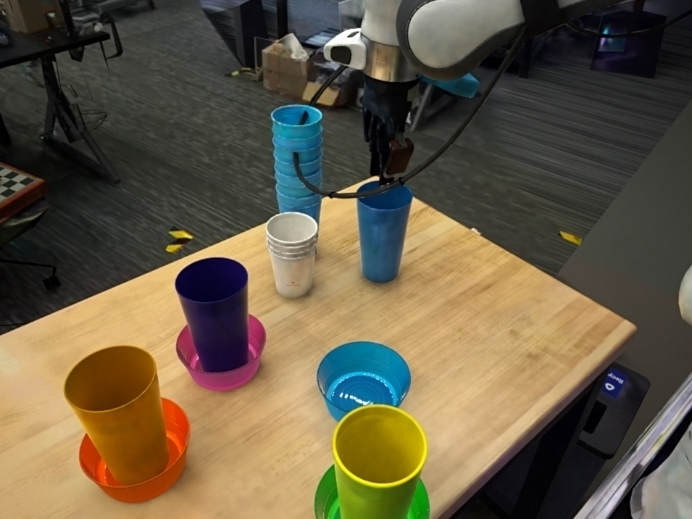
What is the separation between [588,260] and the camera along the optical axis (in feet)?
8.364

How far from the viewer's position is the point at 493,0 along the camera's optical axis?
20.89 inches

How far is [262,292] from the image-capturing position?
921 mm

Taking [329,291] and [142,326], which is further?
[329,291]

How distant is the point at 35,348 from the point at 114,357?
0.899 feet

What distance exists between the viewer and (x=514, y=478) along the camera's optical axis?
1.485m

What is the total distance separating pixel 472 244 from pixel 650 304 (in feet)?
5.444

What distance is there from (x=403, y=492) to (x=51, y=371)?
53.4 cm

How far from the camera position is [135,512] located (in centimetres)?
63.1

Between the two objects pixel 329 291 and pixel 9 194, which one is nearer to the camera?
pixel 329 291

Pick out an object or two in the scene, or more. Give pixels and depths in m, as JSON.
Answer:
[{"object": "orange tumbler", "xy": [127, 393], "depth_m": 0.653}, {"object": "yellow tumbler", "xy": [400, 441], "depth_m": 0.573}, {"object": "violet tumbler", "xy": [214, 339], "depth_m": 0.716}, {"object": "yellow-green tumbler", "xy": [356, 499], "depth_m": 0.518}]

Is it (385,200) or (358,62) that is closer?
(358,62)

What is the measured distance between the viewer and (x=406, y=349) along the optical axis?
830 millimetres

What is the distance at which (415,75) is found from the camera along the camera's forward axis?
0.711 m

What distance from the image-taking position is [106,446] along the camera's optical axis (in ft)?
1.938

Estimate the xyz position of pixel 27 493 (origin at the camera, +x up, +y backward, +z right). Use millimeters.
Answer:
(-263, -646, -358)

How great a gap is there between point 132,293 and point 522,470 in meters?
1.068

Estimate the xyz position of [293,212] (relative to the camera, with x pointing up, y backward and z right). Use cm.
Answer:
(7.6, -91.2, -8.3)
